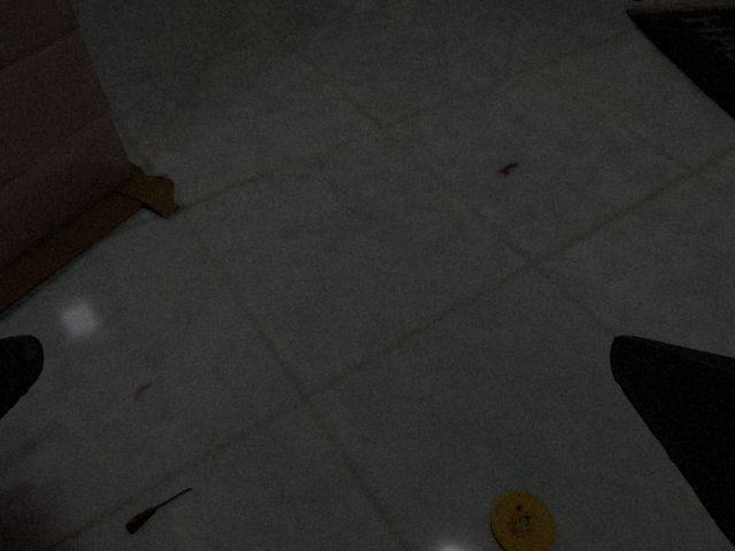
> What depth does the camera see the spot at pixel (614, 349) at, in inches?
around 3.8 inches
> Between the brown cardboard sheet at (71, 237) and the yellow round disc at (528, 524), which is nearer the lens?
the yellow round disc
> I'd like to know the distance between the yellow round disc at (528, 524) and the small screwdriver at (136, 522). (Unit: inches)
around 15.9 inches
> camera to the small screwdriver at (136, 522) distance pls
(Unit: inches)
around 22.0 inches
